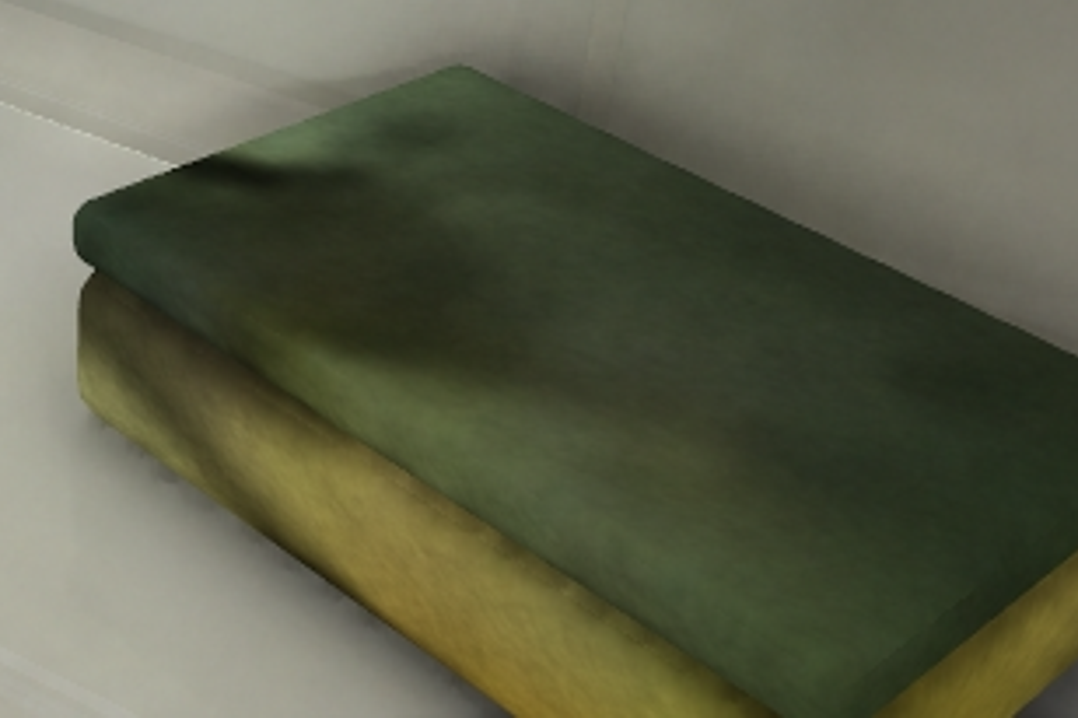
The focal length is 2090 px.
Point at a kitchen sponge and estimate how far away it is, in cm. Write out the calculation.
Location: (355, 306)
Edge pixels: (87, 199), (1068, 665)
Size in pixels = sqrt((1068 - 87)^2 + (665 - 199)^2) = 1086 px
Physical size ≈ 10.8 cm
Depth = focal length * physical size / size in pixels = 2090 * 10.8 / 1086 = 20.8 cm
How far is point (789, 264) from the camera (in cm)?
22.4
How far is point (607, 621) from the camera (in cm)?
18.5
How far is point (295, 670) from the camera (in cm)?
20.4
